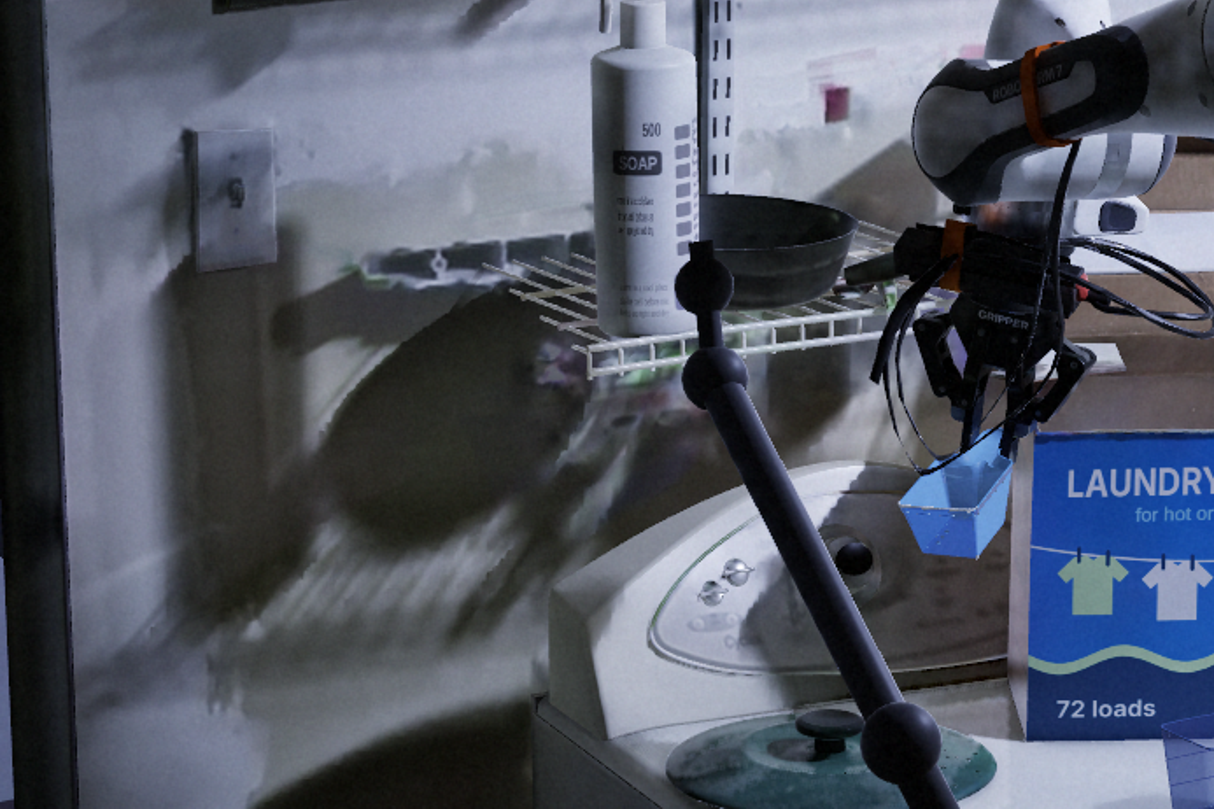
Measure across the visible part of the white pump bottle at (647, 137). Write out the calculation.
Real span ≈ 7.9 cm
Edges: (592, 139), (697, 137)
Span in the image = √((697 − 592)² + (139 − 137)²) = 105 px
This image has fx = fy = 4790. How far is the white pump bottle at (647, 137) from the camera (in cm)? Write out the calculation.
Depth = focal length × real span ÷ span in the image = 4790 × 7.9 ÷ 105 = 360.4 cm
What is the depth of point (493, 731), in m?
3.990
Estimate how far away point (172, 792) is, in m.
3.867
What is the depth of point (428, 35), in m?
3.843
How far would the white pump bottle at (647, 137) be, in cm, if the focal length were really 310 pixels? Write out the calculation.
Depth = focal length × real span ÷ span in the image = 310 × 7.9 ÷ 105 = 23.3 cm
